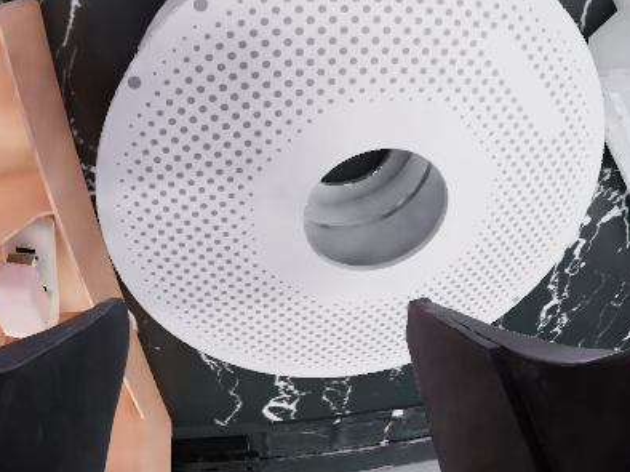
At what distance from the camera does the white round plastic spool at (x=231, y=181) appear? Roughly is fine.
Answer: The camera is 16 cm from the white round plastic spool at (x=231, y=181).
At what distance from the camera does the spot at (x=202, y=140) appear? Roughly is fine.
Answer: The camera is 15 cm from the spot at (x=202, y=140).
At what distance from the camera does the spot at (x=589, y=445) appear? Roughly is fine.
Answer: The camera is 7 cm from the spot at (x=589, y=445).
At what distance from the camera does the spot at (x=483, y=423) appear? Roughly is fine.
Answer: The camera is 10 cm from the spot at (x=483, y=423).
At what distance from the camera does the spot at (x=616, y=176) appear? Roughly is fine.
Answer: The camera is 28 cm from the spot at (x=616, y=176).
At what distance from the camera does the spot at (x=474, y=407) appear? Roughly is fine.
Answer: The camera is 10 cm from the spot at (x=474, y=407).
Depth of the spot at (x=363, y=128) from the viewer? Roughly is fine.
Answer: 16 cm.
